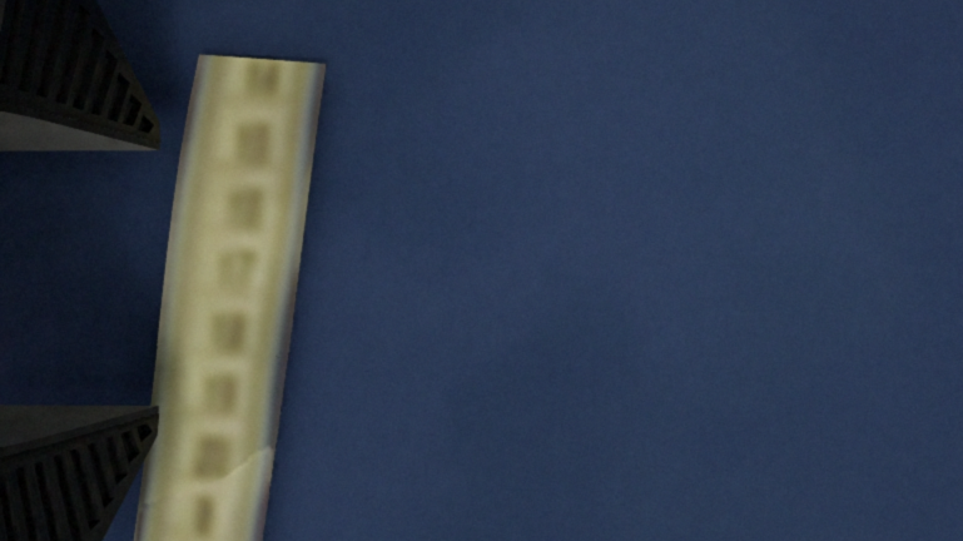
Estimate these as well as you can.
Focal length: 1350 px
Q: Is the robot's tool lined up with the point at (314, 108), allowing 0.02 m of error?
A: no
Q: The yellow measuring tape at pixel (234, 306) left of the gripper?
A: no
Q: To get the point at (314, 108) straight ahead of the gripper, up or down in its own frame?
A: up
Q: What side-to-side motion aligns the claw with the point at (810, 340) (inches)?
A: 4.4 in right
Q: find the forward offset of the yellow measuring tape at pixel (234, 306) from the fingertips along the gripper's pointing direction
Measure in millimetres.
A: ~14 mm
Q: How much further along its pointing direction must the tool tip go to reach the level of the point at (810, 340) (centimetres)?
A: ~1.7 cm
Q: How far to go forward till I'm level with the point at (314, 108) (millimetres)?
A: ~14 mm
